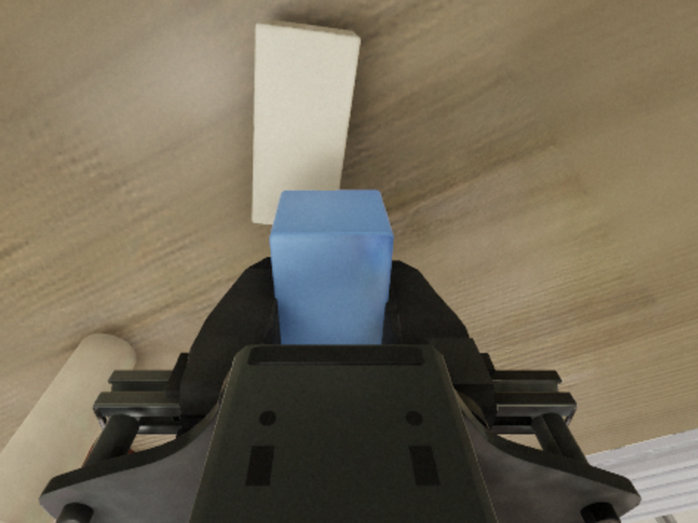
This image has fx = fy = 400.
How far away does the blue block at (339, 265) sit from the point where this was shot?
Approx. 9.3 cm.
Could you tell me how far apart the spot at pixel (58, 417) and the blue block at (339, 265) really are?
Approx. 15.1 cm.
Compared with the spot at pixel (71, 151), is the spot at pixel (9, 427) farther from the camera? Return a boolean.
True
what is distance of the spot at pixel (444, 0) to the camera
Approx. 13.2 cm.
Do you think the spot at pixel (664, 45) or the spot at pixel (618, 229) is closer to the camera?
The spot at pixel (664, 45).
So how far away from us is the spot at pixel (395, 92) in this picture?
Approx. 14.6 cm.
